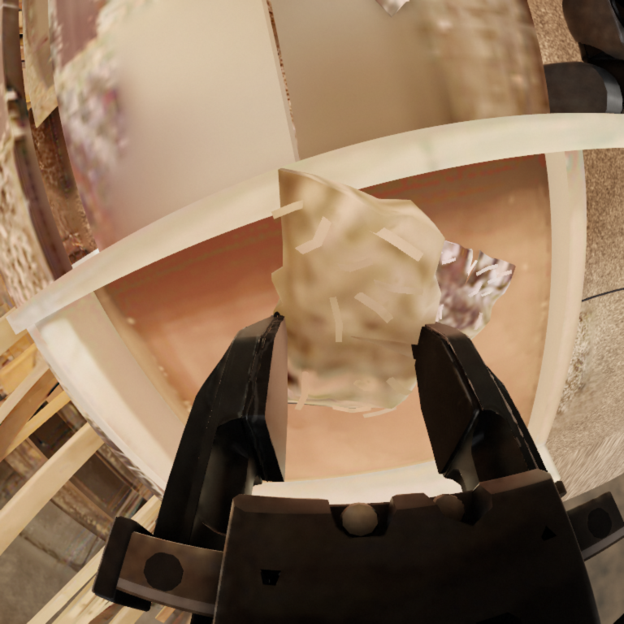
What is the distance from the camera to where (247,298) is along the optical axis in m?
0.230

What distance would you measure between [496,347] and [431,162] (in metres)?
0.193

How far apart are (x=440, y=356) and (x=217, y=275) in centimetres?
18.6

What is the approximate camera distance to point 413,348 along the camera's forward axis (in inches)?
3.86

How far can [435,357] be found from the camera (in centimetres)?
7.7

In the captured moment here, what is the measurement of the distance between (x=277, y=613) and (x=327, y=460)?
34.7cm

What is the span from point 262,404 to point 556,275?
24.6 centimetres

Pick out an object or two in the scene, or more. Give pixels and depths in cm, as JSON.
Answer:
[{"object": "leaning plank", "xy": [78, 450], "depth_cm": 56.7}]

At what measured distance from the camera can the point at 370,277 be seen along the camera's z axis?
0.275 ft

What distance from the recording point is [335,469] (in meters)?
0.338

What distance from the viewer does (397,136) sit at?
0.104 meters

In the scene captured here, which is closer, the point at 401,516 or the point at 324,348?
the point at 401,516

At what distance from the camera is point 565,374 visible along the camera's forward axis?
217 mm

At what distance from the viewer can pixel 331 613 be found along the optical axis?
0.016 metres

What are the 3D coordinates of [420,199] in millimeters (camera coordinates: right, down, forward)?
(71, -73, 184)

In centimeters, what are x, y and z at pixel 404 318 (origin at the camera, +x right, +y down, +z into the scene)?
(2.7, 0.2, 8.8)

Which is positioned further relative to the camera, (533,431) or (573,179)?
(533,431)

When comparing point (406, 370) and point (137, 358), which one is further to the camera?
point (137, 358)
